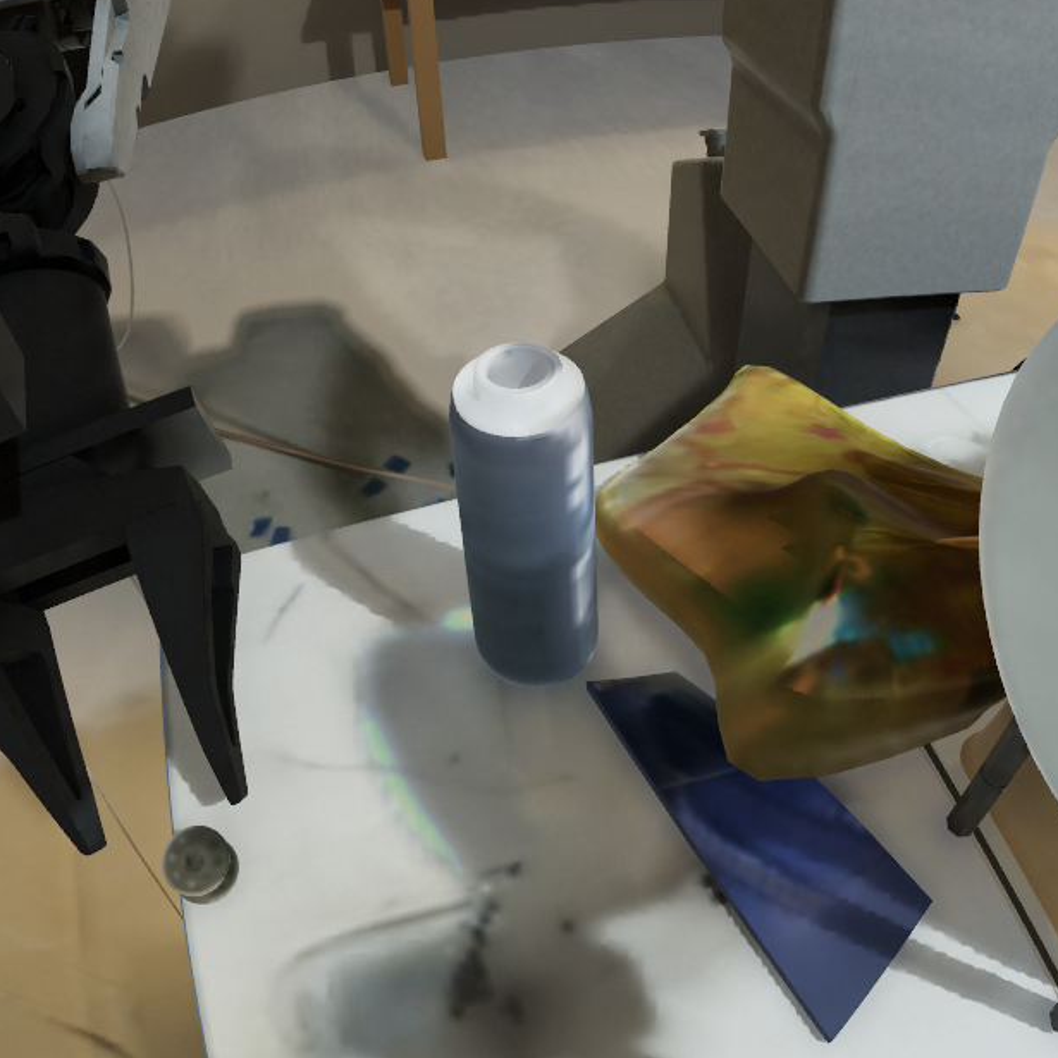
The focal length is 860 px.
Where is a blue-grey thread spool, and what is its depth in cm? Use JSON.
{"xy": [535, 467], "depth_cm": 19.8}
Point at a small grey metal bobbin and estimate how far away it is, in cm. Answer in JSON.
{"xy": [196, 852], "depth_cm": 22.2}
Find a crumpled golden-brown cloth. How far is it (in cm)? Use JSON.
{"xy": [742, 518], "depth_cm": 27.3}
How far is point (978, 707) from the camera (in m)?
0.222
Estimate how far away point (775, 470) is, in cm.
29.8
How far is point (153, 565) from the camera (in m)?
0.189
